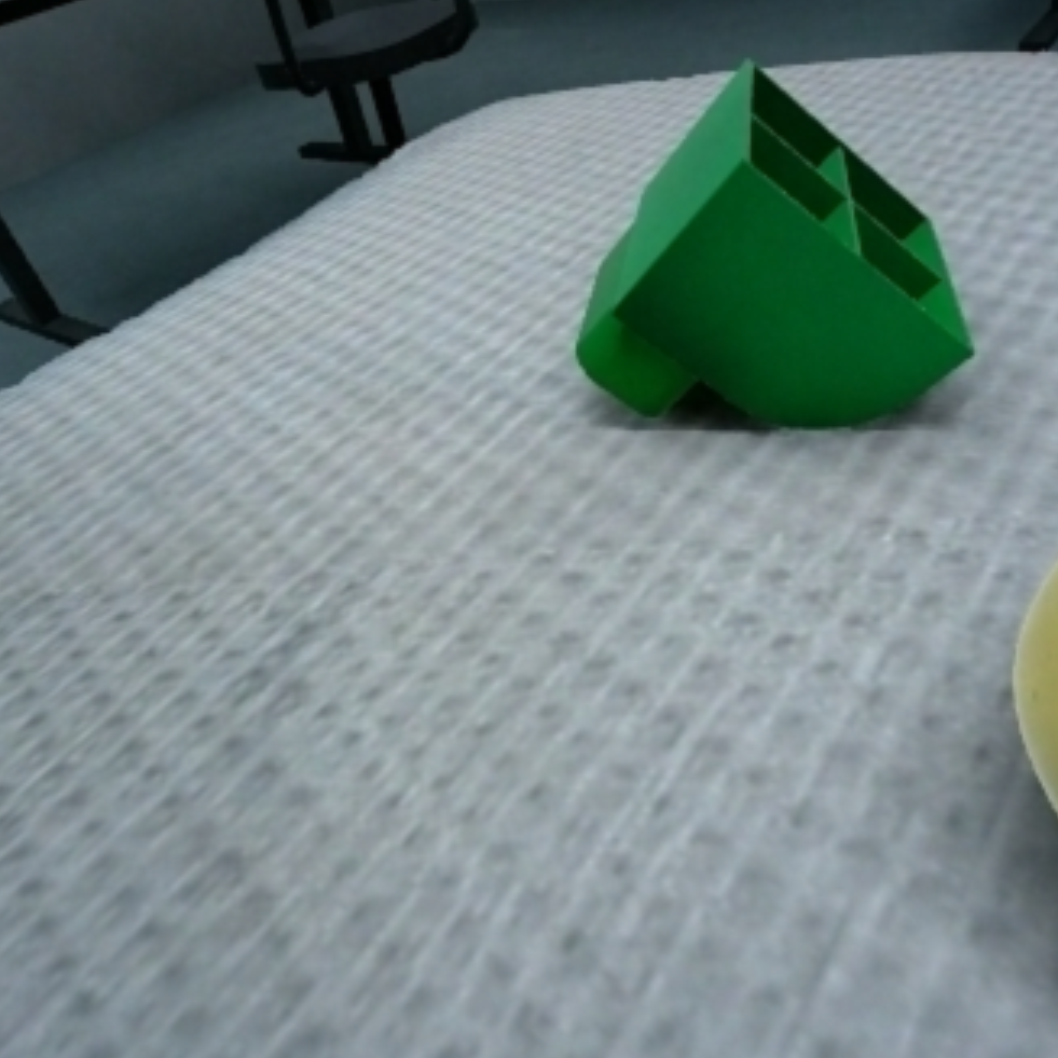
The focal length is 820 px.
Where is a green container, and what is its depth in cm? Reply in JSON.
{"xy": [774, 321], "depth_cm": 15.5}
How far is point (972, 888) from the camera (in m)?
0.10
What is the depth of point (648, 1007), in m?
0.10
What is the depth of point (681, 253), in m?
0.15
